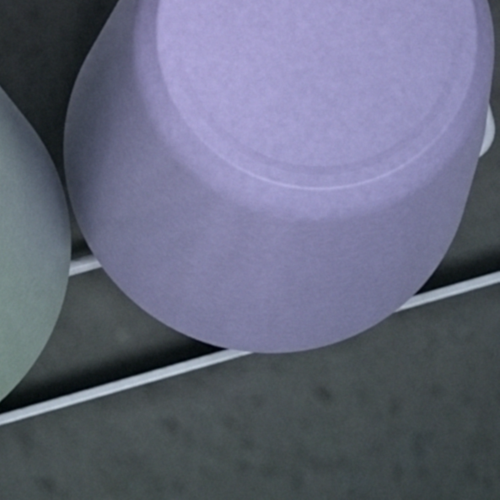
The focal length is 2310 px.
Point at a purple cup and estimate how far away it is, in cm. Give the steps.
Pixel: (282, 218)
Edge pixels: (107, 20), (466, 200)
Apparent span = √((466 − 107)² + (200 − 20)²) = 402 px
Actual span ≈ 7.2 cm
Distance = focal length × actual span ÷ apparent span = 2310 × 7.2 ÷ 402 = 41.4 cm
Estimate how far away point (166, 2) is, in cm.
38.0
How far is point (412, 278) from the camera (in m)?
0.450
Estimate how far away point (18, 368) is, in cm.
45.7
